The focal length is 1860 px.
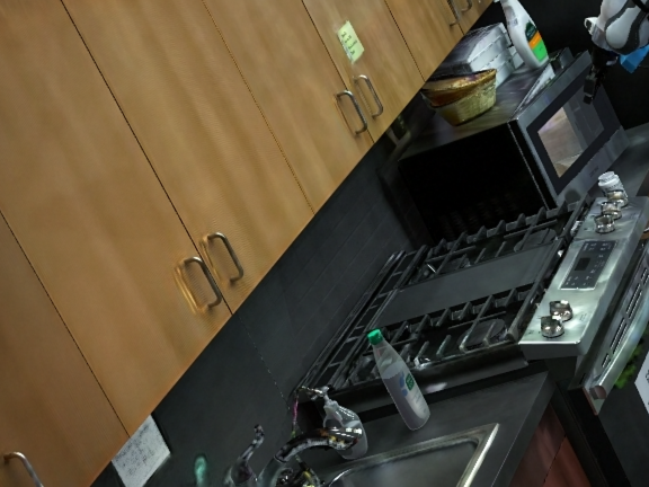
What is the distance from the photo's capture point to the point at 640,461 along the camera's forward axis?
4.101 m

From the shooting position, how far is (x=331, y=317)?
14.735ft

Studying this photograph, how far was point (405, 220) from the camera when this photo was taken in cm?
496.7

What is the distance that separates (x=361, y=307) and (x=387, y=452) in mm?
669

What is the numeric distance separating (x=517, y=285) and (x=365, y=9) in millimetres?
772

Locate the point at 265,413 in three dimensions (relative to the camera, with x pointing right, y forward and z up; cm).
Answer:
(-13.1, 412.2, -37.6)

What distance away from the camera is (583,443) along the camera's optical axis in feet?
13.154

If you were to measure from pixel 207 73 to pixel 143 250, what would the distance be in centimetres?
51.9

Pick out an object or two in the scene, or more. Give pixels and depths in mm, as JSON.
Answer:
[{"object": "griddle plate", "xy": [479, 280], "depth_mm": 4375}, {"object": "wicker basket", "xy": [444, 83], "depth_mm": 4973}, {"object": "cabinet door", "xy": [138, 244], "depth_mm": 3380}]

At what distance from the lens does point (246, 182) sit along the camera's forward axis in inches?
147.94

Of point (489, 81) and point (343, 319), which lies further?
point (489, 81)

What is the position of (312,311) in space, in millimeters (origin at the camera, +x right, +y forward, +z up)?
(-28, 4422, -162)

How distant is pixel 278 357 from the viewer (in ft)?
13.897

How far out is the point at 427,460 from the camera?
153.63 inches

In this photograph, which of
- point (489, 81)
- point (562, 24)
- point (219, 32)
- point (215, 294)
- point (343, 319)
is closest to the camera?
point (215, 294)

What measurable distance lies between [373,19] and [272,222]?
86.4cm

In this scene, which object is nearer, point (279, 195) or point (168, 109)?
point (168, 109)

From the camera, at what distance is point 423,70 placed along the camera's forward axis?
15.163 feet
